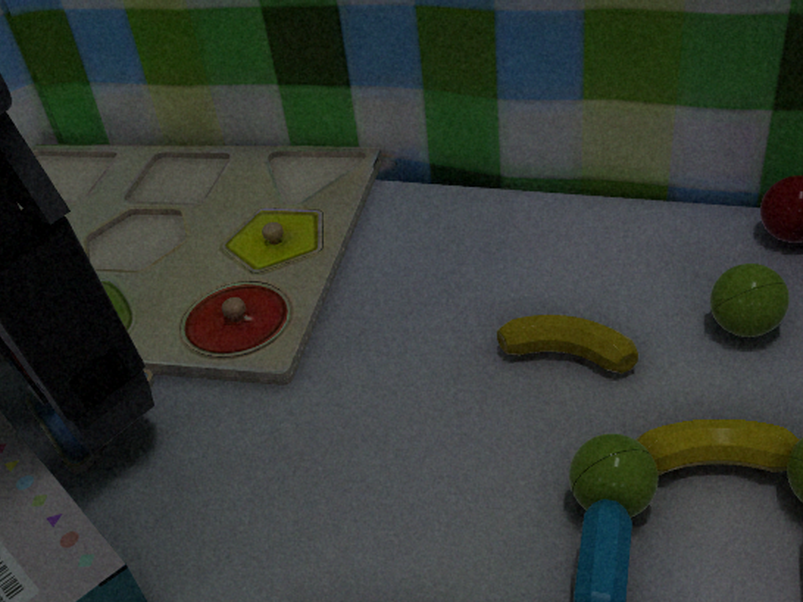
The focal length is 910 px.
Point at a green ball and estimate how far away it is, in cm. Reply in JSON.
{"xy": [759, 287], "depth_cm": 42.5}
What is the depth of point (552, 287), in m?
0.499
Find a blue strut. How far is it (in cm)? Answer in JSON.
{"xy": [603, 515], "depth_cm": 35.1}
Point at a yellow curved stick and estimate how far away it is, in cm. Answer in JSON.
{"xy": [621, 358], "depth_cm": 43.2}
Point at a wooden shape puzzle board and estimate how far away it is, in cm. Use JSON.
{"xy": [196, 202], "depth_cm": 61.2}
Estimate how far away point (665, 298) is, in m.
0.479
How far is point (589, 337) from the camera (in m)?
0.442
